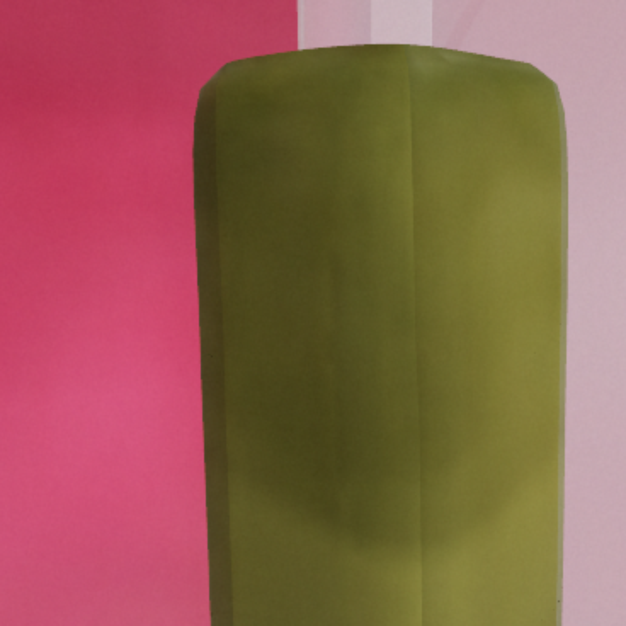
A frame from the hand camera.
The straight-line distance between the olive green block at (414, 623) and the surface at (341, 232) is 4 centimetres.
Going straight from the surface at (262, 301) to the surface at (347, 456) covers 2 centimetres.
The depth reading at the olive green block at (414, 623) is 11 centimetres.
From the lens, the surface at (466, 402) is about 10 centimetres away.
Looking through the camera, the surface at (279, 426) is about 11 centimetres away.
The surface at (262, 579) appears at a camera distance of 12 centimetres.
